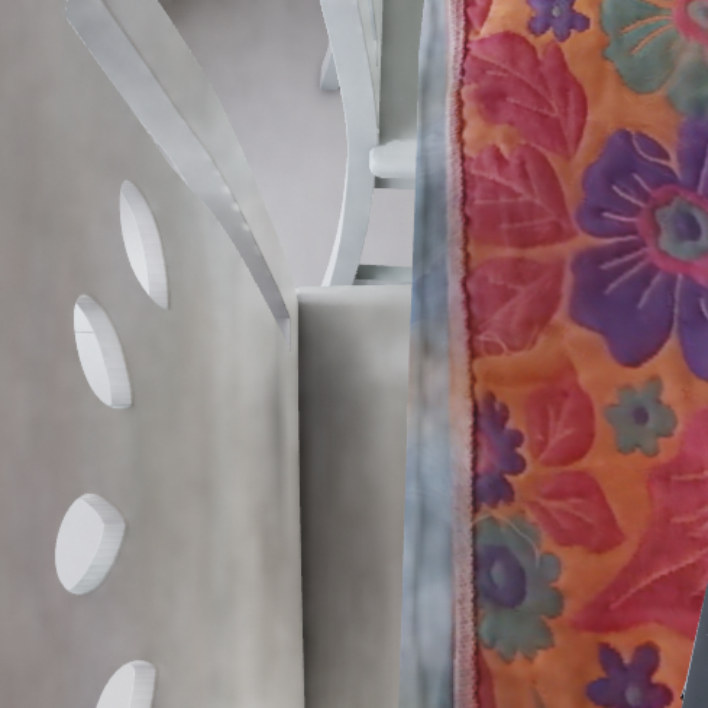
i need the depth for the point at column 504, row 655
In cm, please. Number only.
40
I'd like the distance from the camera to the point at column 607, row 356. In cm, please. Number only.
44
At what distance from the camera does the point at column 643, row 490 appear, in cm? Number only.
42
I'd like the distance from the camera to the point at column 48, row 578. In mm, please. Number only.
339
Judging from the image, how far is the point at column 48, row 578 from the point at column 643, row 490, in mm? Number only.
222
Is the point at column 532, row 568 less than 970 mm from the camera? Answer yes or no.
yes
